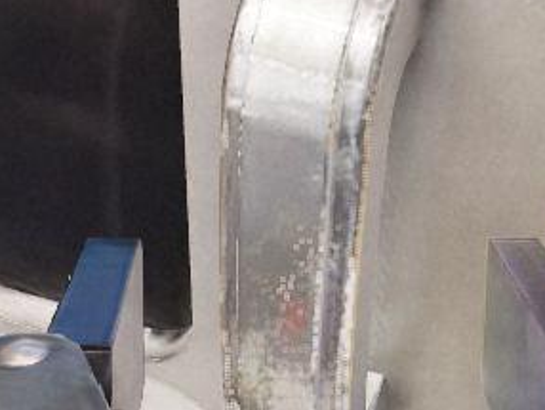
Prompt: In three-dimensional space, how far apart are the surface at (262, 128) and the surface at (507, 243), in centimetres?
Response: I get 3.4 centimetres.

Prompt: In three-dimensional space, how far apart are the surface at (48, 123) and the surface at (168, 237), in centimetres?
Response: I get 3.0 centimetres.

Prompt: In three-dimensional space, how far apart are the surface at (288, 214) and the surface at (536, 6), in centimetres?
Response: I get 4.2 centimetres.

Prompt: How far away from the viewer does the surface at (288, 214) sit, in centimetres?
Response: Approximately 15.5 centimetres.

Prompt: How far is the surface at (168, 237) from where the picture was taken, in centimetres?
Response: Maybe 22.5 centimetres.

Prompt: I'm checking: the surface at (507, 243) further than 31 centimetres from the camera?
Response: no

